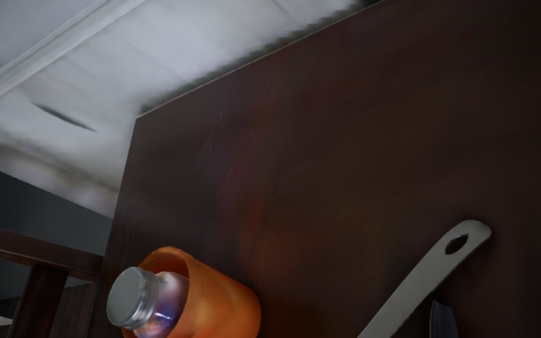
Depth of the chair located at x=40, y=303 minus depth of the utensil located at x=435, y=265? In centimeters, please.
29.5 cm
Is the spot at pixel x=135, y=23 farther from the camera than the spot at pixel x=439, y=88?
yes
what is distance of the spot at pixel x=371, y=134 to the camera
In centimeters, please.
46.2 cm
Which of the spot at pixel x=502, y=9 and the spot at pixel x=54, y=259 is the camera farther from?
the spot at pixel x=54, y=259
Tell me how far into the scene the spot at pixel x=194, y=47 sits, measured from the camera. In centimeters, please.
64.3 cm
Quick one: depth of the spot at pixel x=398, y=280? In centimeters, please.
39.3 cm
